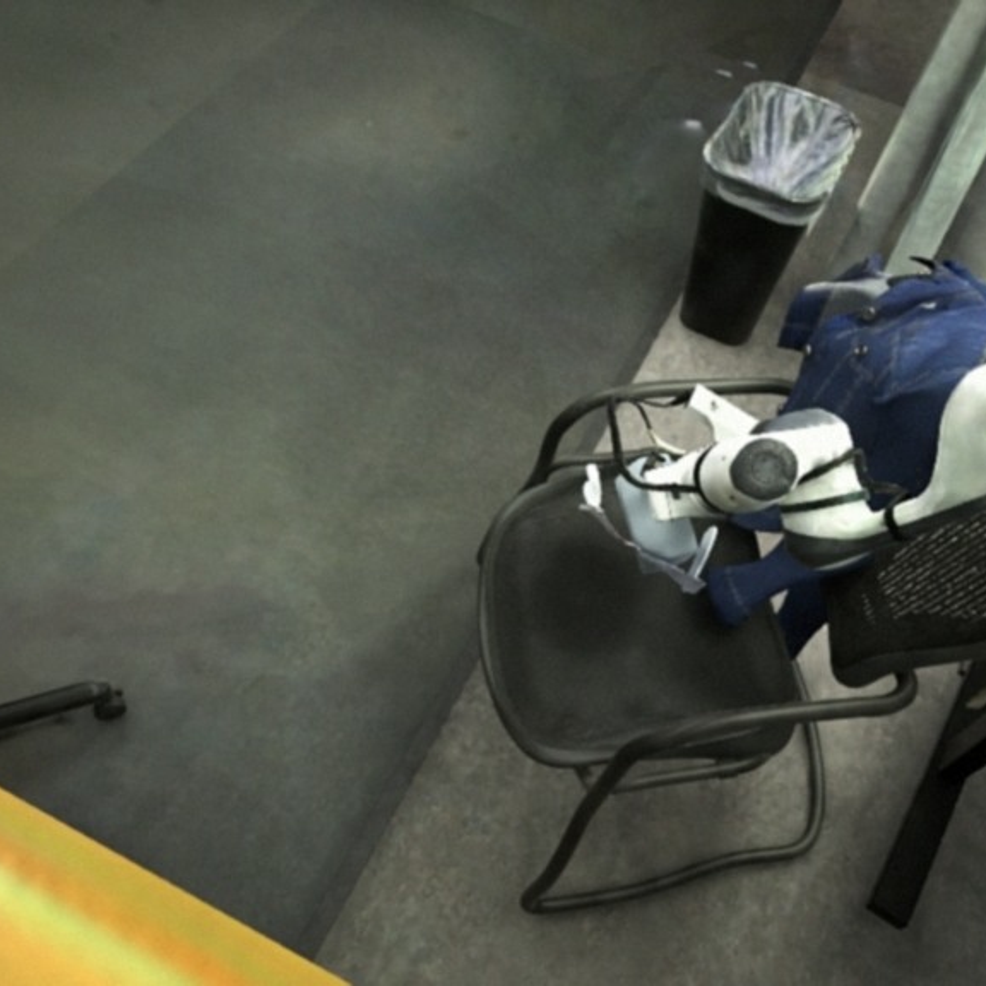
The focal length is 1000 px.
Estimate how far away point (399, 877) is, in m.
1.731
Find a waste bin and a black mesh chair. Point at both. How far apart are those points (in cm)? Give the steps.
Waste bin: pixel (755, 214), depth ≈ 216.3 cm
Black mesh chair: pixel (622, 699), depth ≈ 145.8 cm
Gap across the image ≈ 97.3 cm
Depth gap = 216.3 − 145.8 = 70.5 cm
Distance = √(gap across the image² + depth gap²) = √(97.3² + 70.5²) = 120.2 cm
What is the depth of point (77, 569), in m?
2.001
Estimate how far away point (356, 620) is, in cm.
199.7
